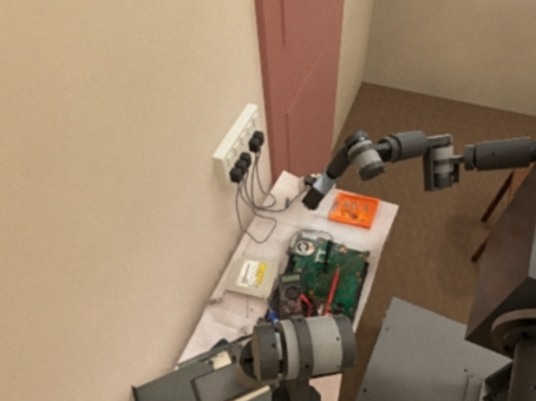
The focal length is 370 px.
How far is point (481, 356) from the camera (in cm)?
138.9
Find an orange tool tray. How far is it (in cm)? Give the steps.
Position in the image: (357, 215)
Opposite edges: (333, 204), (375, 214)
Size in pixels = √((375 − 333)² + (214 − 204)²) = 43 px
Real size ≈ 14.0 cm
Depth = focal length × real size ÷ size in pixels = 370 × 14.0 ÷ 43 = 120.5 cm
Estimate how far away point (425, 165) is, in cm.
100.1
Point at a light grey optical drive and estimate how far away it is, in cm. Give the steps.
Position in the image: (263, 278)
Opposite edges: (231, 271), (274, 281)
Size in pixels = √((274 − 231)² + (281 − 271)²) = 44 px
Real size ≈ 13.0 cm
Depth = focal length × real size ÷ size in pixels = 370 × 13.0 ÷ 44 = 109.3 cm
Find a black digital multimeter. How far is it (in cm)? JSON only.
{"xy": [288, 281], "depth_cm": 103.4}
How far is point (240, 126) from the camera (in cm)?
94.7
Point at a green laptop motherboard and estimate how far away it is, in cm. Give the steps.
Position in the image: (312, 278)
Opposite edges: (296, 264), (360, 283)
Size in pixels = √((360 − 296)² + (283 − 264)²) = 67 px
Real size ≈ 19.0 cm
Depth = focal length × real size ÷ size in pixels = 370 × 19.0 ÷ 67 = 104.9 cm
